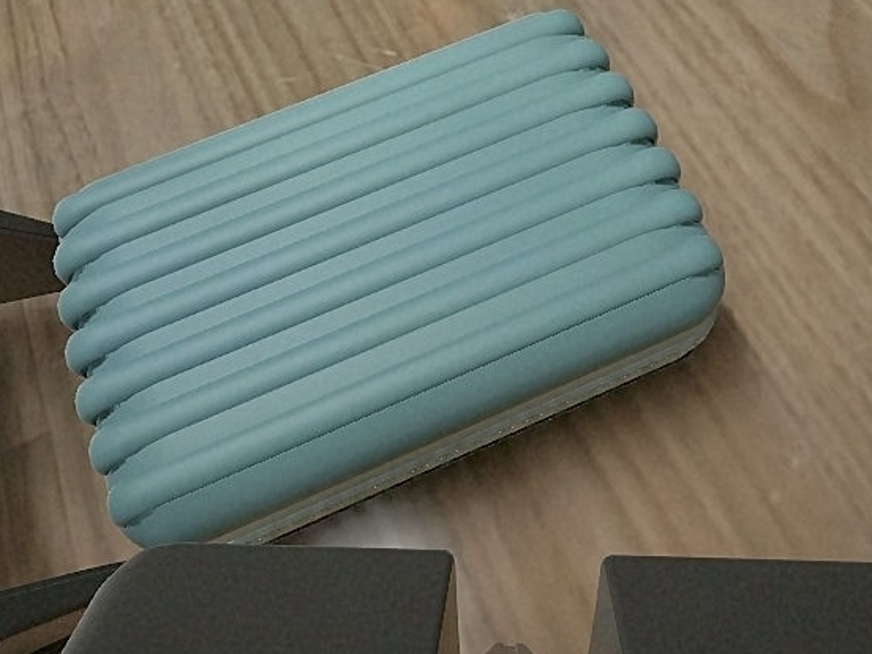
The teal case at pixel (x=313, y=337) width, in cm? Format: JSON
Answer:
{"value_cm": 7.5}
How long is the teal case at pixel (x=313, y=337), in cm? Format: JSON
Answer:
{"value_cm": 11.3}
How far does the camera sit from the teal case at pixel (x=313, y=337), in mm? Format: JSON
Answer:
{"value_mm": 141}
